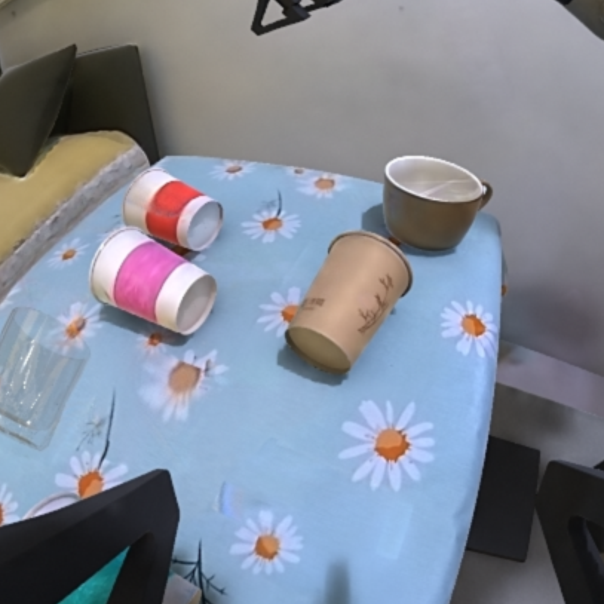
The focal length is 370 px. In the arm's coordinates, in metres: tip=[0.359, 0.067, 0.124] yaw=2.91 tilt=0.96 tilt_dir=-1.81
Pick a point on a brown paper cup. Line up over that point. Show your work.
Brown paper cup: pixel (340, 330)
Where the gripper would land: (333, 556)
Gap right in the image ≈ 0.004 m
Gap up in the image ≈ 0.131 m
Image right, in the arm's axes = (cos(yaw), sin(yaw)) = (cos(2.91), sin(2.91)) = (-0.973, 0.230)
Image up, in the arm's axes = (-sin(yaw), cos(yaw)) = (-0.230, -0.973)
Move = gap right * image right + gap up * image up = 0.004 * (-0.973, 0.230) + 0.131 * (-0.230, -0.973) = (-0.034, -0.127) m
New position = tip + move = (0.359, 0.067) + (-0.034, -0.127) = (0.325, -0.060) m
Distance to move = sqrt((-0.034)^2 + (-0.127)^2) = 0.131 m
Lined up before the move (within 0.02 m)? 0.131 >= 0.02, so no
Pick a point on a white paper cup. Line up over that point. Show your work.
White paper cup: pixel (195, 227)
Where the gripper would land: (333, 556)
Gap right in the image ≈ -0.132 m
Gap up in the image ≈ 0.279 m
Image right, in the arm's axes = (cos(yaw), sin(yaw)) = (cos(2.91), sin(2.91)) = (-0.973, 0.230)
Image up, in the arm's axes = (-sin(yaw), cos(yaw)) = (-0.230, -0.973)
Move = gap right * image right + gap up * image up = -0.132 * (-0.973, 0.230) + 0.279 * (-0.230, -0.973) = (0.064, -0.302) m
New position = tip + move = (0.359, 0.067) + (0.064, -0.302) = (0.423, -0.235) m
Distance to move = sqrt(0.064^2 + (-0.302)^2) = 0.309 m
Lined up before the move (within 0.02 m)? 0.309 >= 0.02, so no
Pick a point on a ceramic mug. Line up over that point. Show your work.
Ceramic mug: pixel (431, 220)
Where the gripper would land: (333, 556)
Gap right in the image ≈ 0.094 m
Gap up in the image ≈ 0.271 m
Image right, in the arm's axes = (cos(yaw), sin(yaw)) = (cos(2.91), sin(2.91)) = (-0.973, 0.230)
Image up, in the arm's axes = (-sin(yaw), cos(yaw)) = (-0.230, -0.973)
Move = gap right * image right + gap up * image up = 0.094 * (-0.973, 0.230) + 0.271 * (-0.230, -0.973) = (-0.154, -0.242) m
New position = tip + move = (0.359, 0.067) + (-0.154, -0.242) = (0.205, -0.175) m
Distance to move = sqrt((-0.154)^2 + (-0.242)^2) = 0.287 m
Lined up before the move (within 0.02 m)? 0.287 >= 0.02, so no
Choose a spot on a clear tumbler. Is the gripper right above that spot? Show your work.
Clear tumbler: pixel (43, 353)
Where the gripper would land: (333, 556)
Gap right in the image ≈ -0.202 m
Gap up in the image ≈ 0.103 m
Image right, in the arm's axes = (cos(yaw), sin(yaw)) = (cos(2.91), sin(2.91)) = (-0.973, 0.230)
Image up, in the arm's axes = (-sin(yaw), cos(yaw)) = (-0.230, -0.973)
Move = gap right * image right + gap up * image up = -0.202 * (-0.973, 0.230) + 0.103 * (-0.230, -0.973) = (0.173, -0.147) m
New position = tip + move = (0.359, 0.067) + (0.173, -0.147) = (0.532, -0.080) m
Distance to move = sqrt(0.173^2 + (-0.147)^2) = 0.227 m
Lined up (within 0.02 m)? 0.227 >= 0.02, so no
